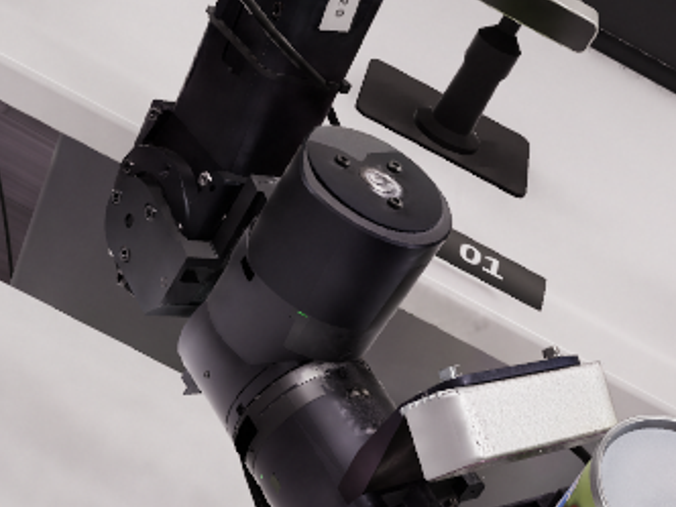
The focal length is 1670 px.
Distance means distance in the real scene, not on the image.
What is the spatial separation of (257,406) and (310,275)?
2.12 inches

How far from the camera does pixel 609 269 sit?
928 millimetres

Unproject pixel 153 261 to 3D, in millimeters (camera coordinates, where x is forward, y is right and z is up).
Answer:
(633, -69, -3)

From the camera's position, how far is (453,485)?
57.8 centimetres

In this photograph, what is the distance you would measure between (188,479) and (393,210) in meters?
0.228

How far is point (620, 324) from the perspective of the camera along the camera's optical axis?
0.879 m

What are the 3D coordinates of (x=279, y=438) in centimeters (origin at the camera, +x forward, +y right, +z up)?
(58.1, -2.0, -6.4)

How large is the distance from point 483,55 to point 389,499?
41.9 cm

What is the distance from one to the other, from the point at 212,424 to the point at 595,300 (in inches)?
8.88

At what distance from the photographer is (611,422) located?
52.9 cm

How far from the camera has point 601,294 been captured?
2.943 ft

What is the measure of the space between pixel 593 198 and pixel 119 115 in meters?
0.318

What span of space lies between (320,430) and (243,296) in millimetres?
55

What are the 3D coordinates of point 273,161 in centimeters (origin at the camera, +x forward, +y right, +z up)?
(62.9, -2.4, 3.4)

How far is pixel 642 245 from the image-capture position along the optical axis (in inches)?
38.54

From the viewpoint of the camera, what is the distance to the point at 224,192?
619 mm

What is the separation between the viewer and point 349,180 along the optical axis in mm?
572

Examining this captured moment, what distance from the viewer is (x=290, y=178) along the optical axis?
0.572m
